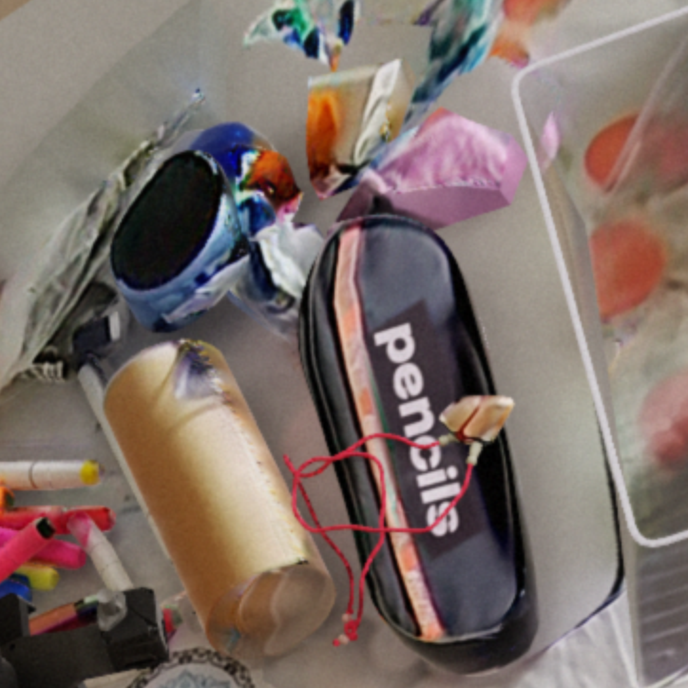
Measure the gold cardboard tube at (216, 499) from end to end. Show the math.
True size ≈ 16.6 cm
Edge pixels: (143, 349), (289, 649)
Size in pixels = √((289 − 143)² + (649 − 349)²) = 334 px
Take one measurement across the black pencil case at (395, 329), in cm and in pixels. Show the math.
True size ≈ 8.7 cm
Edge pixels: (300, 354), (476, 308)
Size in pixels = √((476 − 300)² + (354 − 308)²) = 182 px
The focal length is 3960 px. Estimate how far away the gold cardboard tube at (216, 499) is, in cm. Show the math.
Distance from the camera = focal length × true size / size in pixels = 3960 × 16.6 / 334 = 196.8 cm
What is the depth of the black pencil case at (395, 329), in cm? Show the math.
Distance from the camera = focal length × true size / size in pixels = 3960 × 8.7 / 182 = 189.3 cm
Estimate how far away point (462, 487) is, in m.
1.843
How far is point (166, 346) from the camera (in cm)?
194.6
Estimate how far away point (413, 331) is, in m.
1.900
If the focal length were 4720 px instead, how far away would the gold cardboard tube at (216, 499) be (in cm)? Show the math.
Distance from the camera = focal length × true size / size in pixels = 4720 × 16.6 / 334 = 234.6 cm
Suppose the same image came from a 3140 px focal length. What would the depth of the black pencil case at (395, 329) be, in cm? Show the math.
Distance from the camera = focal length × true size / size in pixels = 3140 × 8.7 / 182 = 150.1 cm
